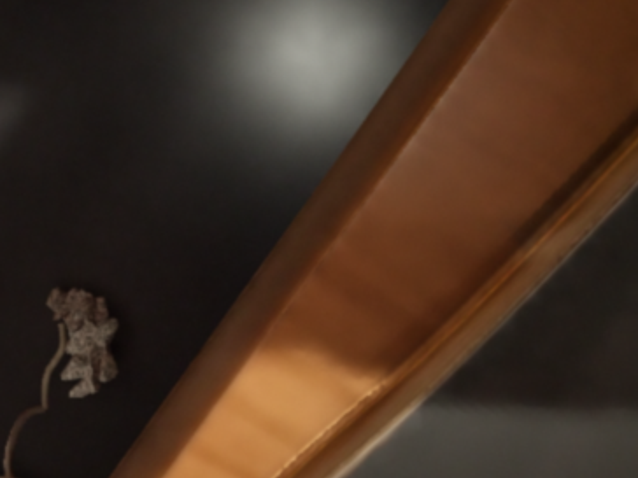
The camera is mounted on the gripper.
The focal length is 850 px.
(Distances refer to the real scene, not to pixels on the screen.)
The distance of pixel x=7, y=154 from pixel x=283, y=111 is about 28.8 cm.
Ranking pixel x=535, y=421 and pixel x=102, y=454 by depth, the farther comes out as pixel x=102, y=454.
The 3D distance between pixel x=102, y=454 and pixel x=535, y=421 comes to 86.3 cm.
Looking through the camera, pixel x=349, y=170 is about 18.1 cm away.
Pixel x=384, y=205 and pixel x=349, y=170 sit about 1.3 cm from each other.
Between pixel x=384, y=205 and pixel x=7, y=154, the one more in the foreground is pixel x=384, y=205.
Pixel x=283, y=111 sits 90.1 cm from the camera.
